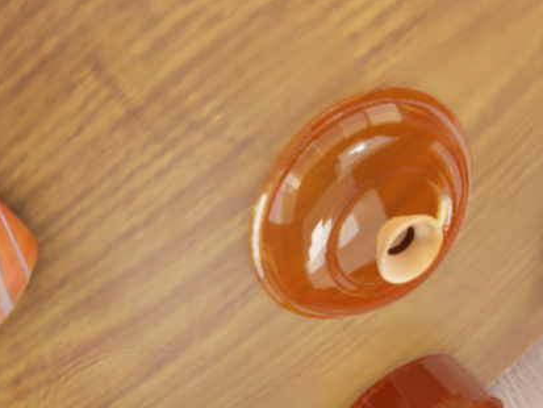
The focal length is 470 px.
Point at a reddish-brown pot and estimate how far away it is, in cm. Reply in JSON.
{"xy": [433, 388], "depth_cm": 18.8}
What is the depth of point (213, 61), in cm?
12.0
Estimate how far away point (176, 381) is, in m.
0.164
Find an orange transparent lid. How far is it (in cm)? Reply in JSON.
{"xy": [314, 253], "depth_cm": 13.6}
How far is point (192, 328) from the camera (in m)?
0.155
